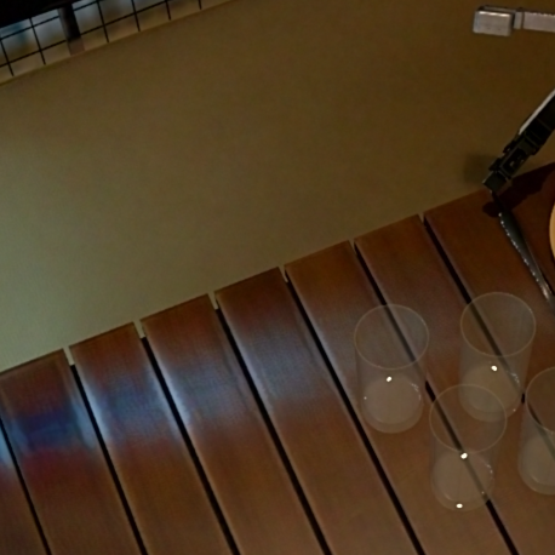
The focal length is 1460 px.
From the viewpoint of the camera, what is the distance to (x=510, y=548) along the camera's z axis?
147.7 cm

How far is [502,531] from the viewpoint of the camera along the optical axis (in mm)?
1486

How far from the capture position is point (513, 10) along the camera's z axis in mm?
1581

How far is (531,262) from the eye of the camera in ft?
5.339

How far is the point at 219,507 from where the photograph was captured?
150.7 centimetres

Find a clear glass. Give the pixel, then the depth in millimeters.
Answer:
[402, 387], 1441 millimeters

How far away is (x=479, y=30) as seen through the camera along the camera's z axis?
1.583 m

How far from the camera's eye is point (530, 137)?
62.21 inches

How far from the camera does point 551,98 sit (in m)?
1.583
